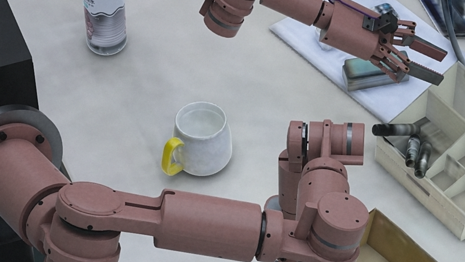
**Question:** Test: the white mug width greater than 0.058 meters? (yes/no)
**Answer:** Yes

